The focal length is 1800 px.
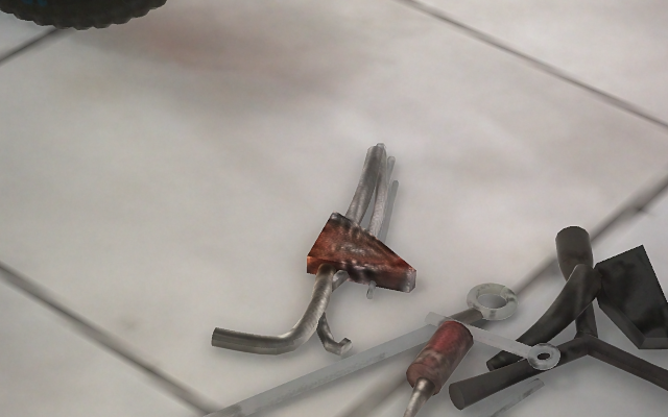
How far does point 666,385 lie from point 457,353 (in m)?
0.125

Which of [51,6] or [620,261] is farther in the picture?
[51,6]

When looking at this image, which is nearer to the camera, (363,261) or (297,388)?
(297,388)

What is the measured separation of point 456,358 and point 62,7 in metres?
0.452

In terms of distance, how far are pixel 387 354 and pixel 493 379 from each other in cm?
6.9

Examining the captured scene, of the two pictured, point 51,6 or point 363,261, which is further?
point 51,6

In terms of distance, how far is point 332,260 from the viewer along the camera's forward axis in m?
1.150

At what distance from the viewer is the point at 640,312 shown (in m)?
1.100

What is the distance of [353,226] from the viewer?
117.8 centimetres

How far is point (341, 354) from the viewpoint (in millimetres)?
1095

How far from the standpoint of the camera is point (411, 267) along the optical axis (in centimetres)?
114.6

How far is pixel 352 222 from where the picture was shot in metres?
1.182

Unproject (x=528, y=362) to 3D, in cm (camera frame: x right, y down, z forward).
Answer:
(11.6, 9.1, 107.2)

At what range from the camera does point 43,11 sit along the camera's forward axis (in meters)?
1.358

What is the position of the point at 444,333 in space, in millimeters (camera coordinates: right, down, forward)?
(66, 75, 1083)

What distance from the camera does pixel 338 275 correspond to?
1147 mm

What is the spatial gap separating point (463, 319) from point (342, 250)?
0.308 feet
